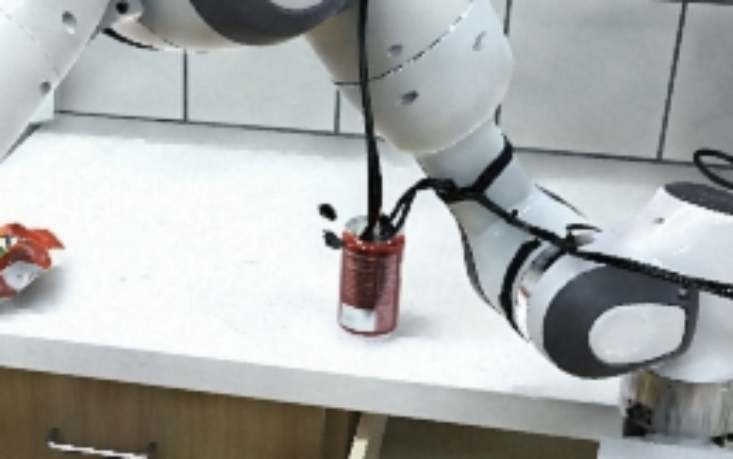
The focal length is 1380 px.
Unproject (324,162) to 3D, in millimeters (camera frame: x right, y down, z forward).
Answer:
(-53, -82, 1723)

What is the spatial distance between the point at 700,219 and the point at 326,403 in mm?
400

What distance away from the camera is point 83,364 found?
1263mm

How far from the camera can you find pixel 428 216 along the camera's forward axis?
1.579m

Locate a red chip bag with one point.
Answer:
[7,273]

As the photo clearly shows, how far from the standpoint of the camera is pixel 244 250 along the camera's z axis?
146.4 centimetres

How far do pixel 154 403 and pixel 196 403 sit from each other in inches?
1.67

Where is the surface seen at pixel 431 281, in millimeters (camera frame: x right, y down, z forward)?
(65, 53, 1418)

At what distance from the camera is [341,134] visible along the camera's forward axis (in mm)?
1815

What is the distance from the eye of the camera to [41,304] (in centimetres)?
131.7

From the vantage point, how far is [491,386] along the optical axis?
1.224m

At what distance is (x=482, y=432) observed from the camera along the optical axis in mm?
1470

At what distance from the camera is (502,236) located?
1.061 metres
